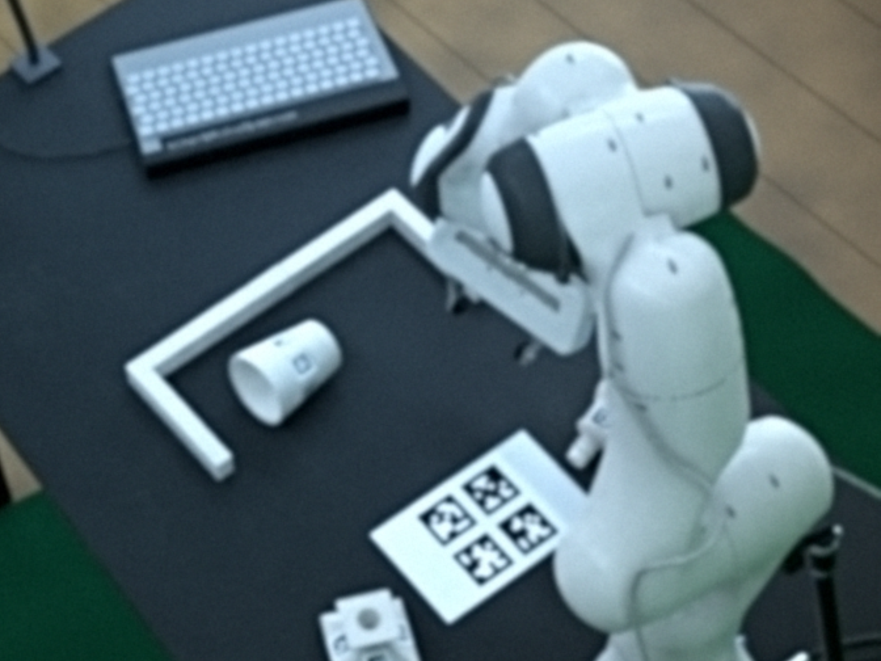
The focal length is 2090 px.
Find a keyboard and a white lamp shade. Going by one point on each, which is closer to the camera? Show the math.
Keyboard: pixel (310, 88), depth: about 255.9 cm
White lamp shade: pixel (277, 382), depth: about 225.4 cm
Comparison: 225.4 < 255.9
Answer: white lamp shade
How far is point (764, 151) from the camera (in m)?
3.409
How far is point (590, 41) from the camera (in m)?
3.583
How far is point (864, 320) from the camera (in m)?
3.198
